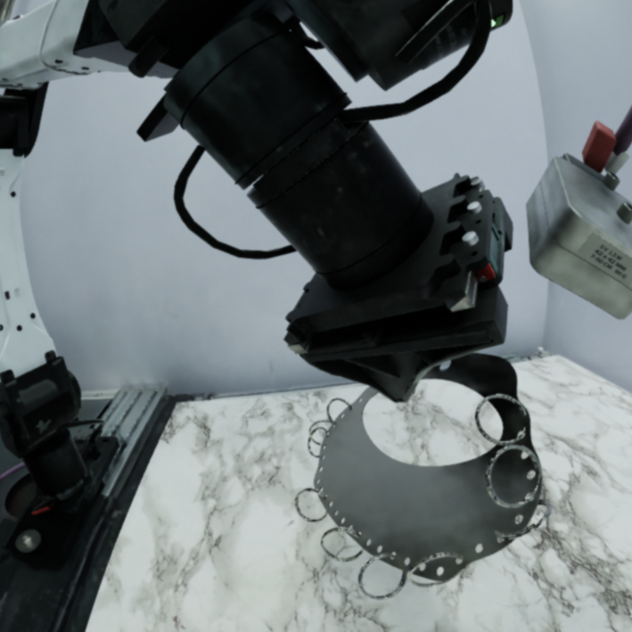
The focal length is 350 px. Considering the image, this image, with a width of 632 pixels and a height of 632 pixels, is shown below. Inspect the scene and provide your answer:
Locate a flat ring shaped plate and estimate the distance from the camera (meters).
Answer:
(427, 502), 0.138 meters

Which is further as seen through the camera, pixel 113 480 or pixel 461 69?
pixel 113 480

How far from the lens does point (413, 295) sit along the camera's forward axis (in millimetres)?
115

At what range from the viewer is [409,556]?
124 mm

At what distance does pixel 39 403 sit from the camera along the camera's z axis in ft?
0.757

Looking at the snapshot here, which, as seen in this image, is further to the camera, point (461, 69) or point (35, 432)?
point (35, 432)

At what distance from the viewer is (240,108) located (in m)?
0.098

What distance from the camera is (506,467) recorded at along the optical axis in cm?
11.7

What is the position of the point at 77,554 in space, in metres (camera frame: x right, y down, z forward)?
(-0.220, 0.213, 0.218)

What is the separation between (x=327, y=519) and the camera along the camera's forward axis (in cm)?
28.2

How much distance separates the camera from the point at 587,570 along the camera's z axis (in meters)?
0.168

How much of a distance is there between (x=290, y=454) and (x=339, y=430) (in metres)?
0.168

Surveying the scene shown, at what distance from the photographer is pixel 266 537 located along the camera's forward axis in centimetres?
26.2

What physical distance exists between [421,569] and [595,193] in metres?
0.271

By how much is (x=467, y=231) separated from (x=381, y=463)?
5.10 inches

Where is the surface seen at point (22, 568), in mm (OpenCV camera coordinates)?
(-270, 225, 182)

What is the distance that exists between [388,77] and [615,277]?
9.5cm

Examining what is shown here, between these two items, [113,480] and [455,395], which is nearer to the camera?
[113,480]
